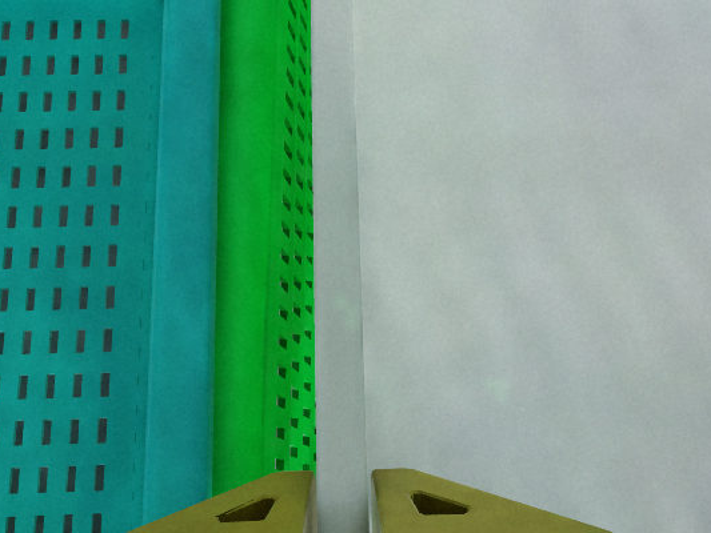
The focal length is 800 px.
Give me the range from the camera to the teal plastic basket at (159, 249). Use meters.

0.173

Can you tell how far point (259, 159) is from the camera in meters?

0.189

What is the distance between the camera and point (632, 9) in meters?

0.201

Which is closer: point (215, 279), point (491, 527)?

point (491, 527)

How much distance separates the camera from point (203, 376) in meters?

0.166

